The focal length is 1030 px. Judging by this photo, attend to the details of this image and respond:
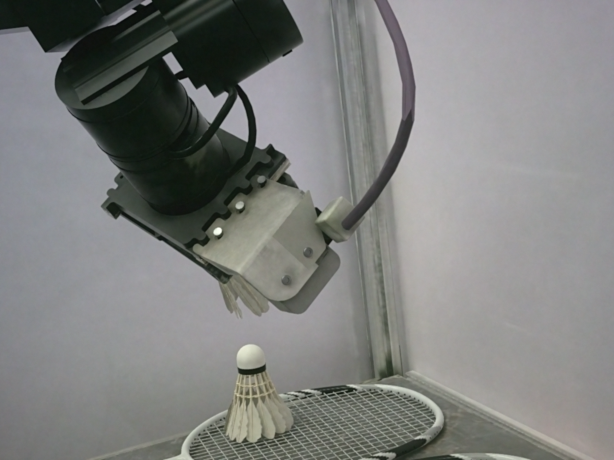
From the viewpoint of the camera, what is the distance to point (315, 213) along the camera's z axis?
56.9 cm

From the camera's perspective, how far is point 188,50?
52.7 centimetres

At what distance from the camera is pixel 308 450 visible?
2.983 feet

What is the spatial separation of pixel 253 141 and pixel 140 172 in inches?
2.59

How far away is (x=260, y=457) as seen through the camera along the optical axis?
0.91m

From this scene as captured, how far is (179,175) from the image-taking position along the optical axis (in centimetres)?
57.6

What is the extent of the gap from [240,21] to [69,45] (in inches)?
3.92

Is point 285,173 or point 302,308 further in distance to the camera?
point 285,173

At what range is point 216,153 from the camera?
23.39 inches

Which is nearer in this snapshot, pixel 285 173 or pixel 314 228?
pixel 314 228

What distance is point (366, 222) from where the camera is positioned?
43.96 inches

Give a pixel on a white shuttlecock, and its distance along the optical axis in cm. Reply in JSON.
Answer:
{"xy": [272, 410], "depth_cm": 95.0}

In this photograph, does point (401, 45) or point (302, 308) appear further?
point (302, 308)

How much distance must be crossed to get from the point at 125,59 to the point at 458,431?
1.757 ft

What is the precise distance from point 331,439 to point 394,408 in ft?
0.28

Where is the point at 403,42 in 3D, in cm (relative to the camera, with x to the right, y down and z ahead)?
(4.6, -9.0, 49.5)

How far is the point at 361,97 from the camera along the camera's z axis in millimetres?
1102

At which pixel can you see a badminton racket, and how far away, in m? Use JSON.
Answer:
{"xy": [389, 453], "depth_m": 0.878}

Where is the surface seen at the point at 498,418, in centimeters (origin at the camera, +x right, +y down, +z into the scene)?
(18.1, 17.8, 97.7)
